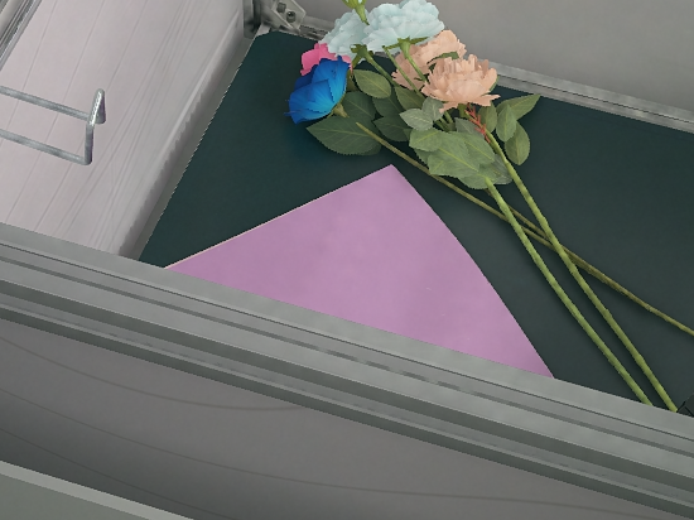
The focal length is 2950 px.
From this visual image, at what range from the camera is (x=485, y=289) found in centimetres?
272.4

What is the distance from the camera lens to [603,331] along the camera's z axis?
106.15 inches

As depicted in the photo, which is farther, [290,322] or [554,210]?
[554,210]

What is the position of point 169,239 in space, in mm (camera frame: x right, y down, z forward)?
(-167, -20, 2771)

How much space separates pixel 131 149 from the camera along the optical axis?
2.75 metres

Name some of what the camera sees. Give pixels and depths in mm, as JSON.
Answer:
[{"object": "peach fake peonies", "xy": [471, 159], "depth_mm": 2780}, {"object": "pale blue fake peonies", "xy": [413, 18], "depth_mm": 2808}, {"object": "blue fake rose", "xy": [352, 106], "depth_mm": 2844}]

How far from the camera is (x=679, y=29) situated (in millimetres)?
2831

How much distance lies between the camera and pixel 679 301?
106.95 inches

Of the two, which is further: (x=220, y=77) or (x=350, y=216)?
(x=220, y=77)

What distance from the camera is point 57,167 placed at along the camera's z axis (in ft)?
8.37

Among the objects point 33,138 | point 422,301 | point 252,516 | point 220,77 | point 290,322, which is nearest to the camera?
point 290,322

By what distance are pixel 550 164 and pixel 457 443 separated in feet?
5.27

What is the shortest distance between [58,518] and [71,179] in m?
1.37

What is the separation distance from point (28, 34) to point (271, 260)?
1.481ft

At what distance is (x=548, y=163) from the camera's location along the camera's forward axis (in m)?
2.82

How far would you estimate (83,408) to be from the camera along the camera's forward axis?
1.32 metres

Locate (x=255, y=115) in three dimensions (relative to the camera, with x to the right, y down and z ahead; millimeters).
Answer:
(-89, -141, 2865)

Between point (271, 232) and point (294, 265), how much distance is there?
45mm
